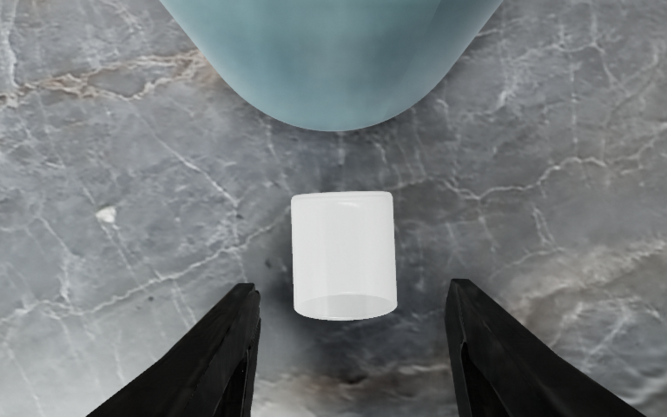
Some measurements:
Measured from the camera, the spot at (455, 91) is 10.7 centimetres away.
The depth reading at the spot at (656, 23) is 10.7 centimetres.
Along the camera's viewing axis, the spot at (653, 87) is 10.7 centimetres out.
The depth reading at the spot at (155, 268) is 10.7 centimetres.
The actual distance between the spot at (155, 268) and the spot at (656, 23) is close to 15.9 centimetres.
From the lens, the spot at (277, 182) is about 10.7 centimetres away.
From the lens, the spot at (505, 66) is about 10.7 centimetres away.
